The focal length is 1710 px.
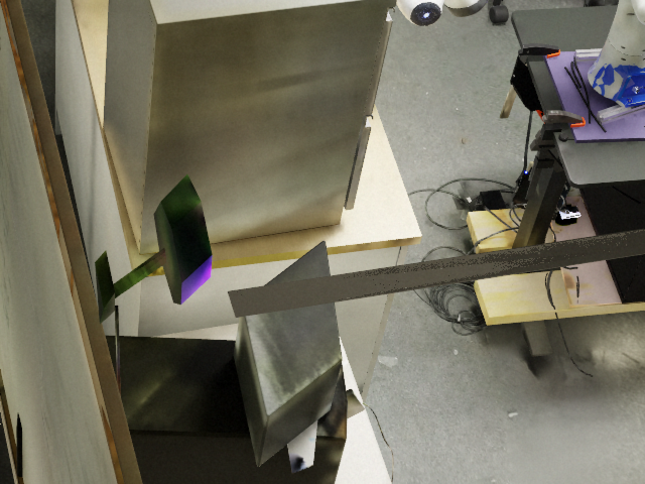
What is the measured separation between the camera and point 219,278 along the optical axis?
148.28 inches

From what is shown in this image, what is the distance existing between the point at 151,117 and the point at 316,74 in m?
0.338

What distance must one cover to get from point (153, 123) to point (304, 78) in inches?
12.26

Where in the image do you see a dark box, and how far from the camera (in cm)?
(275,402), 302.9 cm

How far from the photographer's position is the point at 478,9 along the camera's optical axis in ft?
12.799

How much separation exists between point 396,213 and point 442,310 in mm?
1038

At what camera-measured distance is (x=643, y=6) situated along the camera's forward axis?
3.959 m

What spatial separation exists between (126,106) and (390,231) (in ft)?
2.170

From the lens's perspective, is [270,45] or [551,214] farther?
[551,214]

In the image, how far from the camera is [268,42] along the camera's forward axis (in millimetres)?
3274

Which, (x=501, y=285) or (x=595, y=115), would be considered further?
(x=501, y=285)

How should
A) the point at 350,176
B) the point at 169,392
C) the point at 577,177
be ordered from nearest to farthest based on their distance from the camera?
the point at 169,392, the point at 350,176, the point at 577,177

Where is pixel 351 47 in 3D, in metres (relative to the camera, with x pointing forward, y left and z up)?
(3.354, -0.056, 0.381)

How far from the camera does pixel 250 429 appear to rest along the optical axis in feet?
10.408

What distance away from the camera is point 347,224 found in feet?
12.473

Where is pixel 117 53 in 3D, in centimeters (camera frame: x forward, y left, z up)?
(358.1, 42.9, 39.4)

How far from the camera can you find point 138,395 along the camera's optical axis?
320.5cm

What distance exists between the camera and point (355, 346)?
412.0 cm
